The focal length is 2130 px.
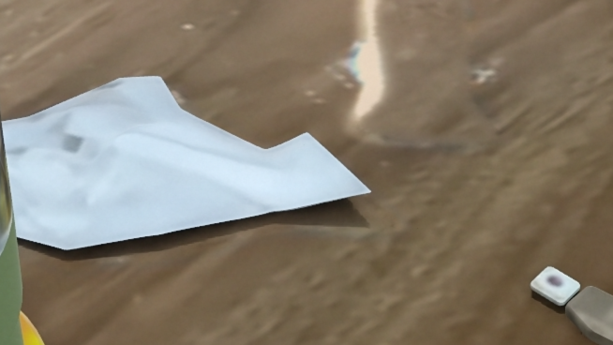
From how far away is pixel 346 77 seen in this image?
0.423 meters

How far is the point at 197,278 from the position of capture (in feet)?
1.247

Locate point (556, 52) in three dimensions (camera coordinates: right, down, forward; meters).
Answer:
(0.051, -0.024, 0.430)

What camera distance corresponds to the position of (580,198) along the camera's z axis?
0.399m

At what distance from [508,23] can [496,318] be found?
3.29 inches

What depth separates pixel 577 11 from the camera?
0.441m

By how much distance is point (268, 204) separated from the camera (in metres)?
0.391

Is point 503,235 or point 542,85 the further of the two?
point 542,85

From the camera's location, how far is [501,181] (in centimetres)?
40.2

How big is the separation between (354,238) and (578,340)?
0.046 metres

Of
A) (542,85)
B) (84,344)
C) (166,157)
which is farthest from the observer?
(542,85)

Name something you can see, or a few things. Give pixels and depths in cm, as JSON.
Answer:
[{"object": "white crumpled tissue", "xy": [161, 168], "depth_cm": 39.2}]

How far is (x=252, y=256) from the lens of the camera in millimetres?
385

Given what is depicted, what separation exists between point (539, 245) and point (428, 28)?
0.213 feet

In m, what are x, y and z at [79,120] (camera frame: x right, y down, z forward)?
(-0.043, -0.010, 0.405)

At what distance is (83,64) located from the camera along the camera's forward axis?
0.423 metres

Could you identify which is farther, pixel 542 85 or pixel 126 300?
pixel 542 85
